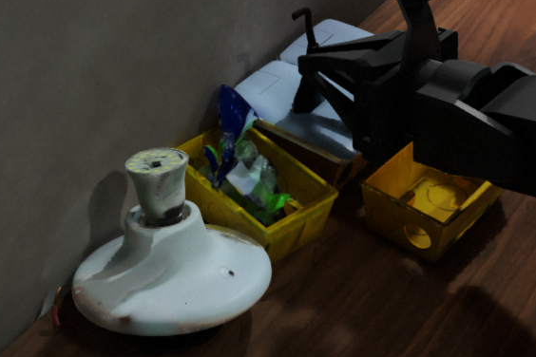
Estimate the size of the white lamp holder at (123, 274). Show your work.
Physical size ≈ 9.3 cm
Edge pixels: (123, 235), (222, 326)
Apparent size = √((222 - 123)² + (326 - 235)²) = 134 px
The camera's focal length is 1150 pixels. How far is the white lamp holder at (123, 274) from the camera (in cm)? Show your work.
Distance from the camera = focal length × physical size / apparent size = 1150 × 9.3 / 134 = 79.8 cm
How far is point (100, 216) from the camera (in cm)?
81.7
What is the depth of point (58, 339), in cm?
77.5
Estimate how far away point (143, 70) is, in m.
0.797
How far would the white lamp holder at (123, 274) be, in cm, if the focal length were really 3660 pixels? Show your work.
Distance from the camera = focal length × physical size / apparent size = 3660 × 9.3 / 134 = 254.0 cm
